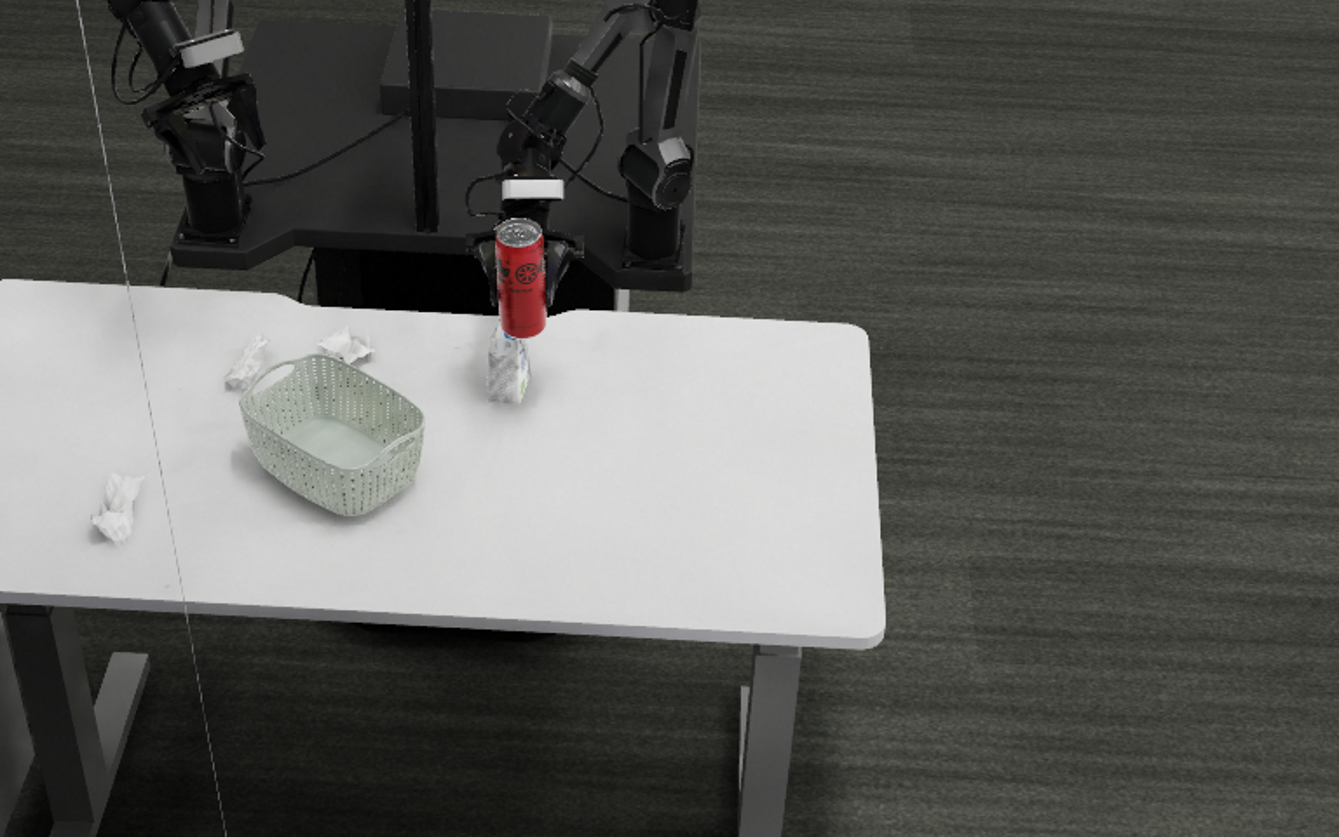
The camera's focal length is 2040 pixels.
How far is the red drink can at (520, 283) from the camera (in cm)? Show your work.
Physical size ~ 15.1 cm
Opposite edges: (518, 218), (523, 339)
Size in pixels = sqrt((523 - 518)**2 + (339 - 218)**2) = 121 px
Distance from the camera = focal length * physical size / size in pixels = 2040 * 15.1 / 121 = 254.6 cm
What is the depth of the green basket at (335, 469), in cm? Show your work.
Physical size ~ 17.3 cm
Opposite edges: (294, 491), (365, 373)
Size in pixels = sqrt((365 - 294)**2 + (491 - 373)**2) = 138 px
Distance from the camera = focal length * physical size / size in pixels = 2040 * 17.3 / 138 = 255.7 cm
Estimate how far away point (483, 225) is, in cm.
287.8
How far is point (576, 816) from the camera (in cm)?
304.7
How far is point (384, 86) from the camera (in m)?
3.063
